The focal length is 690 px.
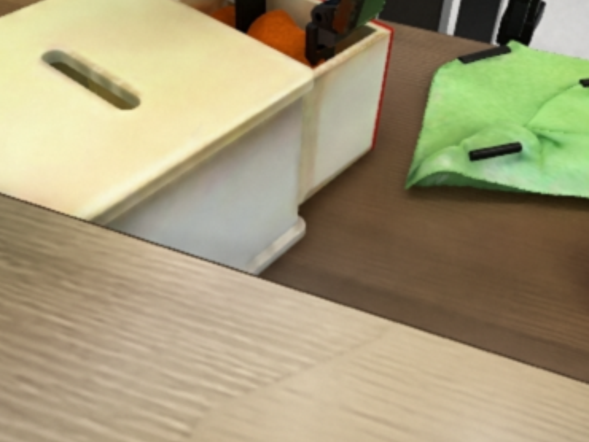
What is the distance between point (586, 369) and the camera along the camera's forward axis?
0.344 m

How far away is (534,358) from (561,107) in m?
0.215

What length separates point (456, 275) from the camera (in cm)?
38.5

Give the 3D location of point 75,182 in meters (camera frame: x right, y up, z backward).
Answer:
(-0.083, 0.015, -0.268)

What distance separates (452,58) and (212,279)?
392mm

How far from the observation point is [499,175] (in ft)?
1.382

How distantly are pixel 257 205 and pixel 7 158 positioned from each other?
12.2 cm

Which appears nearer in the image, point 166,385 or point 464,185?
point 166,385

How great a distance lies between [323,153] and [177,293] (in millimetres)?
207

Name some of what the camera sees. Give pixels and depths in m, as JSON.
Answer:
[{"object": "green cloth", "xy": [538, 137], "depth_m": 0.441}]

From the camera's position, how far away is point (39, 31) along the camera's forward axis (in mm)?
342

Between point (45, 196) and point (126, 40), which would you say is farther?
point (126, 40)

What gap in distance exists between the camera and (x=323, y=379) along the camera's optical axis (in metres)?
0.190

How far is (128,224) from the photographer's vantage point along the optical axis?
0.921 ft

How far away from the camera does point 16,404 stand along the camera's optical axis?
7.22 inches

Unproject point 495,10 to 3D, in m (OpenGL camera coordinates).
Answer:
(0.400, 0.419, -1.345)

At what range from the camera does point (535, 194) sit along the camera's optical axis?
434mm

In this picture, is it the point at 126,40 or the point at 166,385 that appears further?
the point at 126,40
